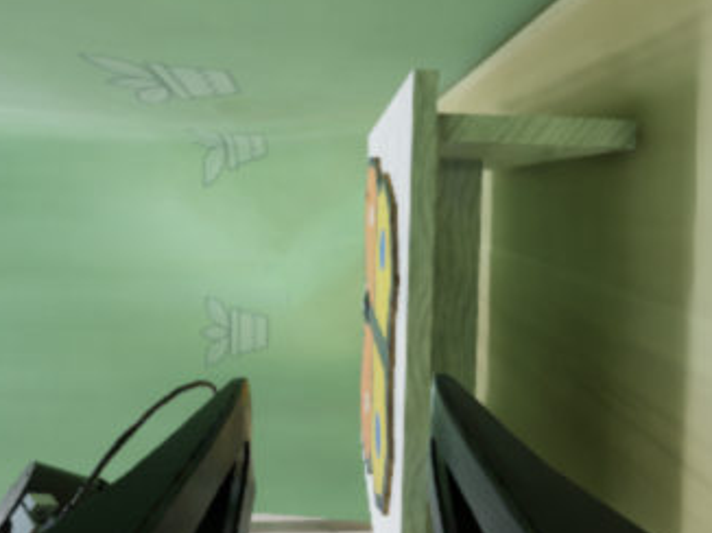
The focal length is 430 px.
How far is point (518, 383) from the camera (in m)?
0.291
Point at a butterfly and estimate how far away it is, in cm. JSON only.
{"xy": [392, 271], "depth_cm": 18.7}
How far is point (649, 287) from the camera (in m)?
0.175
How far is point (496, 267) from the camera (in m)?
0.334
